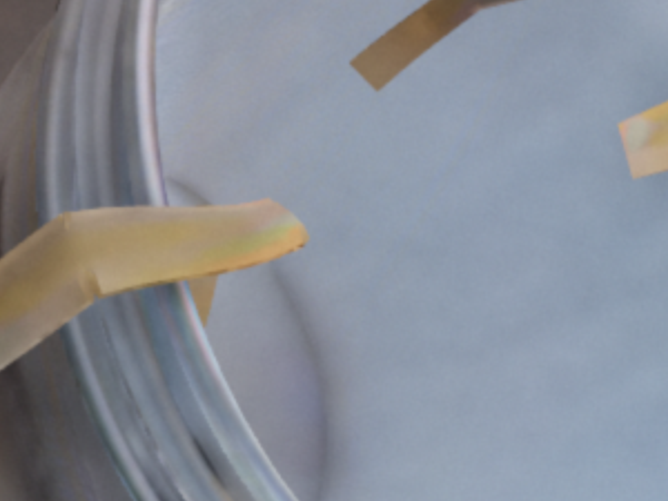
Measured from the camera, the surface at (508, 159) sits behind the surface at (637, 172) by 10.0 cm.
The depth at the surface at (604, 1) is 56.5 cm.
In camera coordinates, the surface at (252, 455) has a depth of 32.6 cm.
The range from the camera to the surface at (254, 366) is 74.7 cm.
